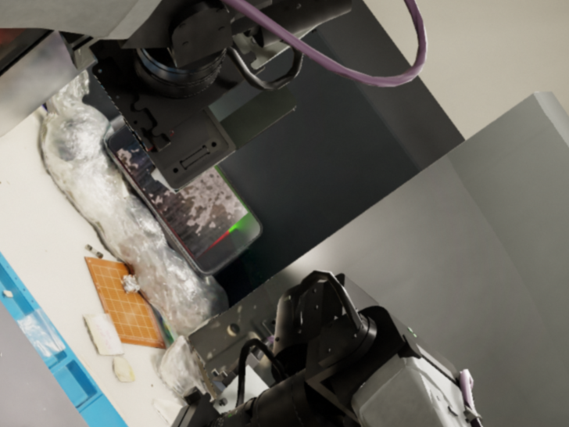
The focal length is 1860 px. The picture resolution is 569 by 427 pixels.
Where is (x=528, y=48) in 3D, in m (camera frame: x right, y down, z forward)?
(0.257, -0.173, 1.955)

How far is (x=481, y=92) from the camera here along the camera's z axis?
198.6 centimetres

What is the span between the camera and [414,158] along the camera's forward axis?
1.728 metres

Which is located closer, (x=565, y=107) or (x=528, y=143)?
(x=528, y=143)

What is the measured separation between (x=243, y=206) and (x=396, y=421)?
2.149ft

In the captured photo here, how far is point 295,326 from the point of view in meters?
1.260

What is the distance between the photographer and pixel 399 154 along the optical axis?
1.726 metres

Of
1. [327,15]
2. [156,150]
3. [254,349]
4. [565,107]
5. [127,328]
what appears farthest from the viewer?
[565,107]

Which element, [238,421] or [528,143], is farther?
[528,143]

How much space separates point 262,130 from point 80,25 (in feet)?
0.805

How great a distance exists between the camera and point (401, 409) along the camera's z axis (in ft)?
3.708

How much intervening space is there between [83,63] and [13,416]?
35.0 cm

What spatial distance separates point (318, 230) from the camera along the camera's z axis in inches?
69.15

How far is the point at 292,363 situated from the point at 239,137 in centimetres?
16.5

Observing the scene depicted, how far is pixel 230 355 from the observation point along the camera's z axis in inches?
65.05

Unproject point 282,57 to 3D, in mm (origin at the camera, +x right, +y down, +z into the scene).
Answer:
(-2, -146, 1733)

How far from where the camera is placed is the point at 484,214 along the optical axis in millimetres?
1541
